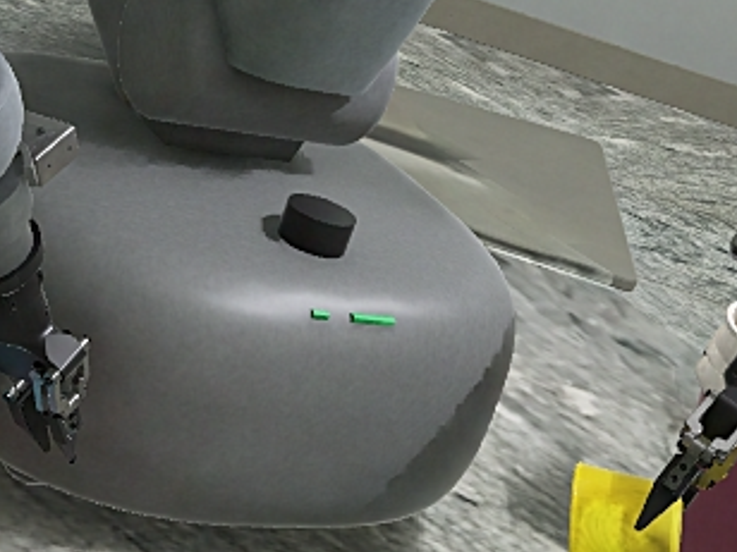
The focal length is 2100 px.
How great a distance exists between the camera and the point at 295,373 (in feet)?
5.45

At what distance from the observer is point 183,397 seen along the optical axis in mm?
1630

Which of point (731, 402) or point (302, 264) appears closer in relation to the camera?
point (731, 402)

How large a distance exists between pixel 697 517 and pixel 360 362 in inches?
17.72

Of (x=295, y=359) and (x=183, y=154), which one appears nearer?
(x=295, y=359)

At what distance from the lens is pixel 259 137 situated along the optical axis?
6.112 ft

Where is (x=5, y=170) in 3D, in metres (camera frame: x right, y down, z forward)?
(-0.216, -0.063, 1.247)

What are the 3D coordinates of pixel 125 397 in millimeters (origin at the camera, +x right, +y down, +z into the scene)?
(-189, 95, 1624)

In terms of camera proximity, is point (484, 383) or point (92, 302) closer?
point (92, 302)

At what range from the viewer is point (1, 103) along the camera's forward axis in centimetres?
118.4

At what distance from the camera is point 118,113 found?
73.52 inches

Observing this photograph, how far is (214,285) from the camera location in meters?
1.63

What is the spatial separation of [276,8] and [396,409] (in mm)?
342

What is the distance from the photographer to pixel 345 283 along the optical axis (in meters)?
1.70

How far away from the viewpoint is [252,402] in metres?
1.65

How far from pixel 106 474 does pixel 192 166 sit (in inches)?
11.85

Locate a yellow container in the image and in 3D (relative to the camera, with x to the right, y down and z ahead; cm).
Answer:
[597,500], at (16.3, 16.0, 149.6)

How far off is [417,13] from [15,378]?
0.54m
